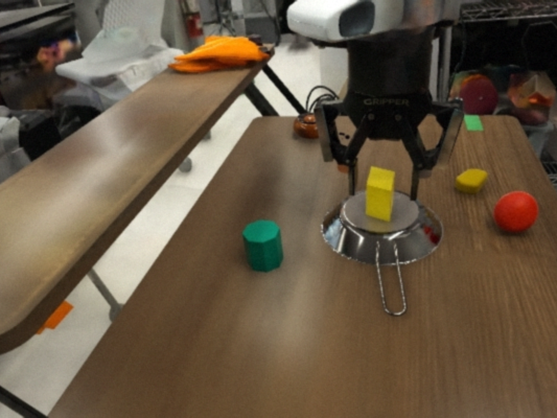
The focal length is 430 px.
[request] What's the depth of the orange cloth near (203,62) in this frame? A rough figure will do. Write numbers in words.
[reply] Sixty-five centimetres
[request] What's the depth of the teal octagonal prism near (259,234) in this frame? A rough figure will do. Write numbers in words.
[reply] Forty-four centimetres
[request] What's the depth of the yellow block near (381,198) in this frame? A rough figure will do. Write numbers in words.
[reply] Forty-five centimetres
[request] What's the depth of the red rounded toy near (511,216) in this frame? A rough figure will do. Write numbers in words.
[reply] Forty-five centimetres
